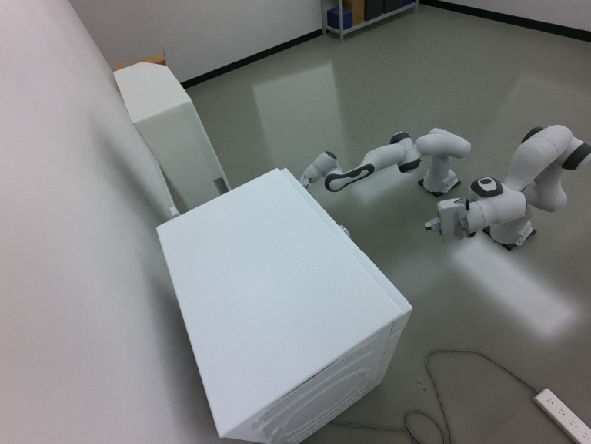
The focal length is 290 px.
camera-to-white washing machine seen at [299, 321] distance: 63 cm
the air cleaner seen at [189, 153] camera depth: 105 cm
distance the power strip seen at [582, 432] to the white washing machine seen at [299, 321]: 125 cm
